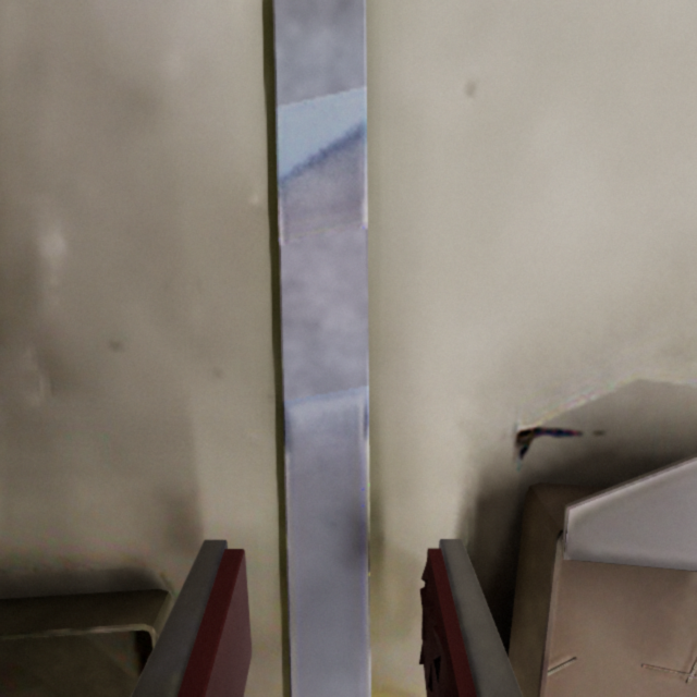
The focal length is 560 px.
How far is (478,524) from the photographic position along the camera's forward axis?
0.11 metres

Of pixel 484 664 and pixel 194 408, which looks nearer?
pixel 484 664

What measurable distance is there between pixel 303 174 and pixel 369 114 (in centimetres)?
1.6

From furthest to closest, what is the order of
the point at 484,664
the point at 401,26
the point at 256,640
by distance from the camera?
the point at 256,640 → the point at 401,26 → the point at 484,664

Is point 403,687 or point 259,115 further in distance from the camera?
point 403,687

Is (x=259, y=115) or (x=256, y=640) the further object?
(x=256, y=640)

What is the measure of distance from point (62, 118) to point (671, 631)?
0.484 ft

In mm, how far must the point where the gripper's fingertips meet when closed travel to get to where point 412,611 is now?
31

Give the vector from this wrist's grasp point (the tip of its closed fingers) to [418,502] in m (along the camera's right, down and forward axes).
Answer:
(0.016, -0.011, 0.019)

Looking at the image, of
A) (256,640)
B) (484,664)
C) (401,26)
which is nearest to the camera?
(484,664)

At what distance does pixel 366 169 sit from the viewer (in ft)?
0.30

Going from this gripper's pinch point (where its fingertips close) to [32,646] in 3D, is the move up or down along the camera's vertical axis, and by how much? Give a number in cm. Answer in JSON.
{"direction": "down", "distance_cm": 2.1}

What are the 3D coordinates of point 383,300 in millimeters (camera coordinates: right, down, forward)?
(6, -9, 100)

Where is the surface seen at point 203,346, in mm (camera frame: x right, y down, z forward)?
(-27, 0, 103)

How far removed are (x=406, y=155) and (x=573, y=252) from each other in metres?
0.03

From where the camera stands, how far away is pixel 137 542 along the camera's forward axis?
111mm

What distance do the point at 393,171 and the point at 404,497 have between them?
61 millimetres

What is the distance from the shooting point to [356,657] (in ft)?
0.36

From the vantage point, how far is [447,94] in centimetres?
9.3

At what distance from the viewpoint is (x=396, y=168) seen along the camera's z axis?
95 mm

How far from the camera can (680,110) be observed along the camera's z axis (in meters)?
0.09

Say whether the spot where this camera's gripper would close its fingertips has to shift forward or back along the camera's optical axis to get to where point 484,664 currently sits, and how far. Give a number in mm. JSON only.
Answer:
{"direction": "back", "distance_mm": 25}

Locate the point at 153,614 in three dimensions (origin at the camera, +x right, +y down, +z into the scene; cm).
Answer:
(-3.7, 5.0, 10.4)

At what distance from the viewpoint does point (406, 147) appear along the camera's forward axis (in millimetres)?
95

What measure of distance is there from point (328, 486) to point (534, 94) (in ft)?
0.25

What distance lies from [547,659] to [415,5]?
11.0 centimetres

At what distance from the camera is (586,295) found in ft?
0.33
